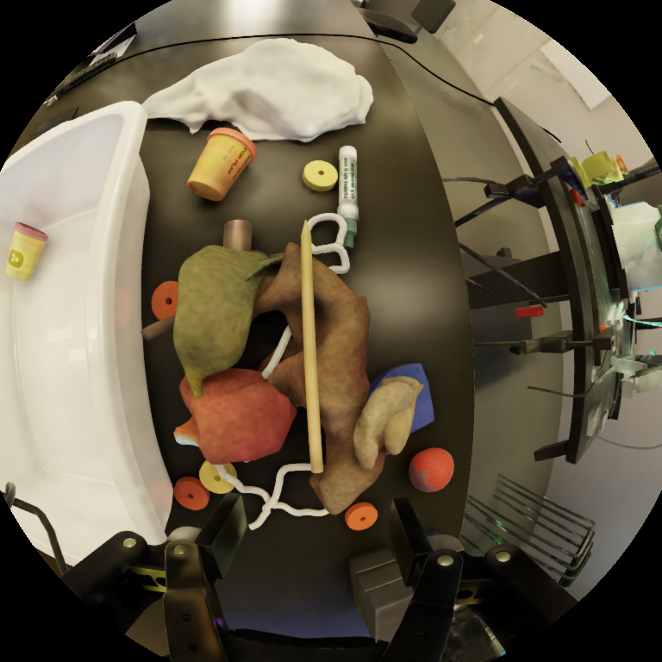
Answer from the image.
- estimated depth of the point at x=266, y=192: 0.22 m.
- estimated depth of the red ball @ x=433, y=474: 0.20 m.
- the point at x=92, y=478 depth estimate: 0.15 m.
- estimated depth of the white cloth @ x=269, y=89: 0.17 m.
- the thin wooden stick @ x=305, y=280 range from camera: 0.16 m.
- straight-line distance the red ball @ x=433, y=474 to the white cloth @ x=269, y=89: 0.43 m.
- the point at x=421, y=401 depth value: 0.23 m.
